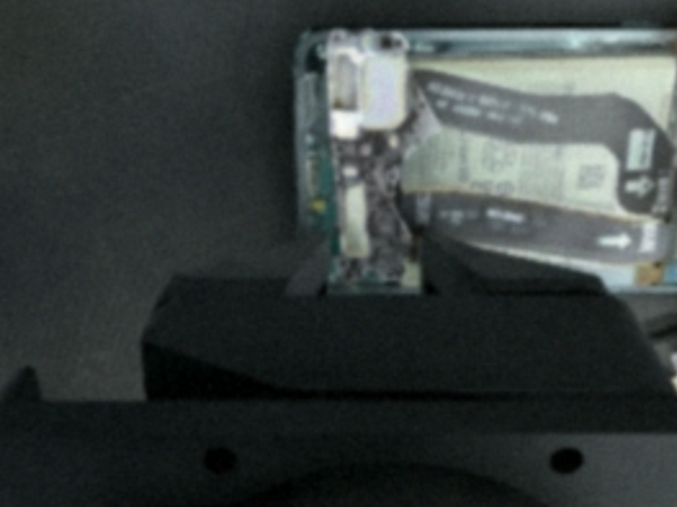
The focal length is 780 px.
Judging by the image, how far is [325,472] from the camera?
91 mm

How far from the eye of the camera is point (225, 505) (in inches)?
3.74

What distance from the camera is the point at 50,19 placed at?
0.579ft

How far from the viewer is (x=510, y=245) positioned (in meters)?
0.19

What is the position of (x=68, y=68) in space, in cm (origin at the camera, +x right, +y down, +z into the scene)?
(-6.3, -4.4, 18.2)

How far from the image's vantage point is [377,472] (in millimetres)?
90

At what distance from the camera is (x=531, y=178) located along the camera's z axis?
18.5cm

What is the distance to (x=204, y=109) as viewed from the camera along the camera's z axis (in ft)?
0.61

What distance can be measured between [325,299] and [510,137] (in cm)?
8.6

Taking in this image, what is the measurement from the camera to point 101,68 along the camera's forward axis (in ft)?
0.60

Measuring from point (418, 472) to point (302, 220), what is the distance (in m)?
0.11

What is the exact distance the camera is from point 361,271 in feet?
0.64

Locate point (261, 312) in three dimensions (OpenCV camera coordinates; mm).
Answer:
(-11, 8, 111)

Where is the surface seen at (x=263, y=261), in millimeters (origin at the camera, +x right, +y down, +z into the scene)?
(-13, 1, 135)
